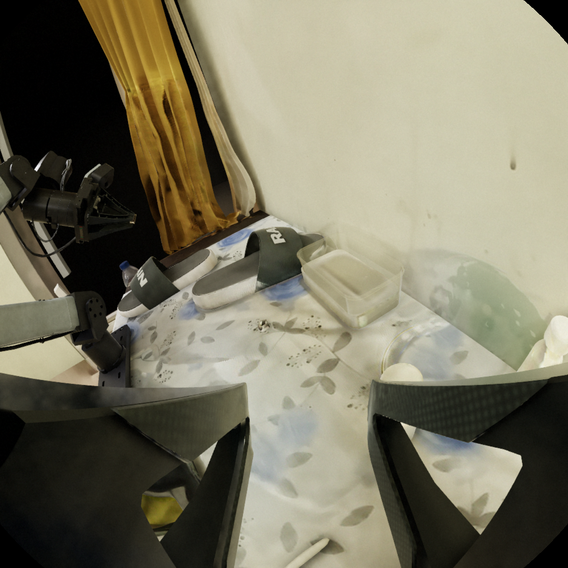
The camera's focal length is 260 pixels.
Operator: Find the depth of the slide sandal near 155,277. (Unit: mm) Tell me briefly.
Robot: It's 522 mm away.
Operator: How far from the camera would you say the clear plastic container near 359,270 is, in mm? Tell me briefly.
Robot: It's roughly 387 mm from the lens.
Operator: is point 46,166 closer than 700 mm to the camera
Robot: Yes.
